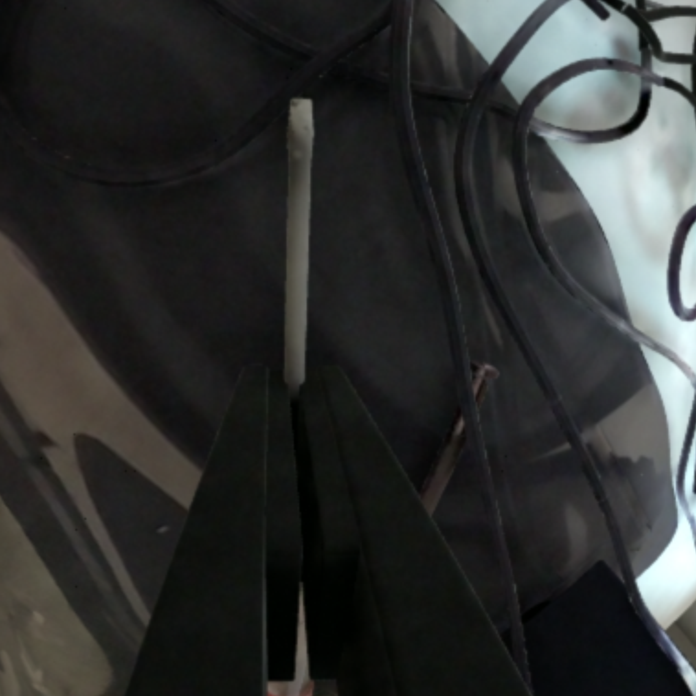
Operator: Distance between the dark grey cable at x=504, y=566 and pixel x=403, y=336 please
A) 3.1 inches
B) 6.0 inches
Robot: A
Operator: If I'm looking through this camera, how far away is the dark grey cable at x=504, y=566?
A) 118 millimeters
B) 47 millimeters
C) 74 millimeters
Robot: A
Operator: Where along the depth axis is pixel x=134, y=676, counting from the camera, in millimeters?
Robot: 17 millimeters
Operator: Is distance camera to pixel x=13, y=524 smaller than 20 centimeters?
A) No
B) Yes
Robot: B
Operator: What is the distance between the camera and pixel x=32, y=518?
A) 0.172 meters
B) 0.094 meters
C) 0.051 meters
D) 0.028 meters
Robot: B
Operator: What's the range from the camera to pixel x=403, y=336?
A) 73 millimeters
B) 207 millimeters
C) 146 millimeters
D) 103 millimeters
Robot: D
